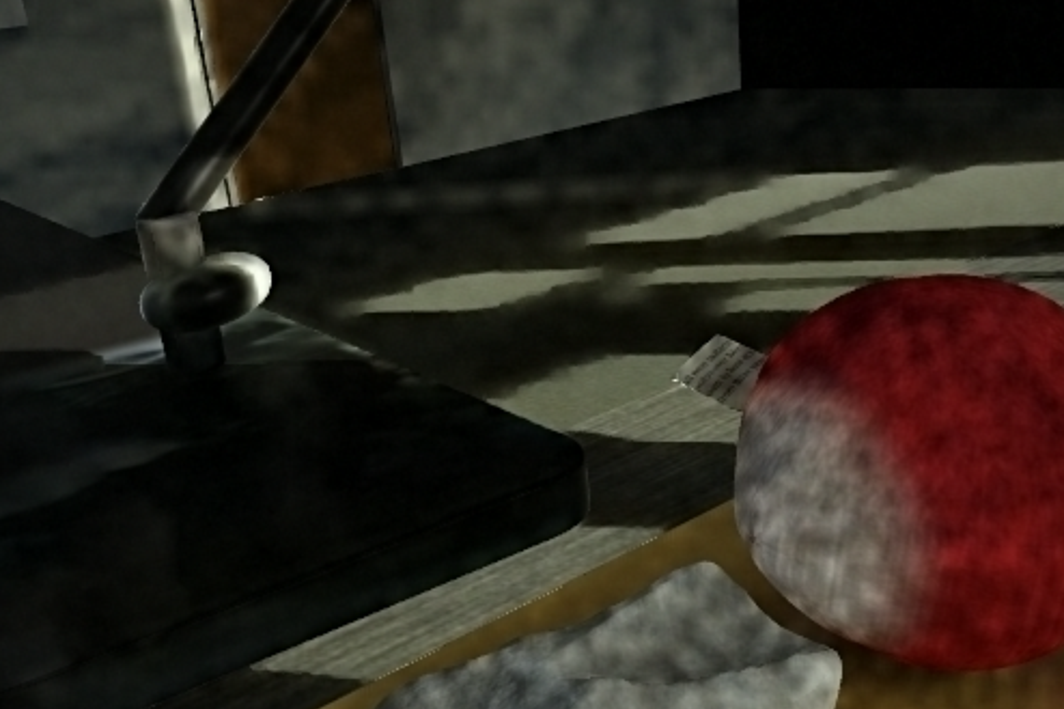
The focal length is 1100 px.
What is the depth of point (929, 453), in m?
0.179
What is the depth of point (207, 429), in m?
0.352
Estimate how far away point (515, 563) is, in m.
1.784
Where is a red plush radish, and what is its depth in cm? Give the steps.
Location: (976, 492)
Opposite edges: (970, 275), (998, 667)
Size in pixels = √((998 - 970)² + (667 - 275)²) = 393 px
True size ≈ 6.8 cm
Distance from the camera = focal length · true size / size in pixels = 1100 · 6.8 / 393 = 19.0 cm
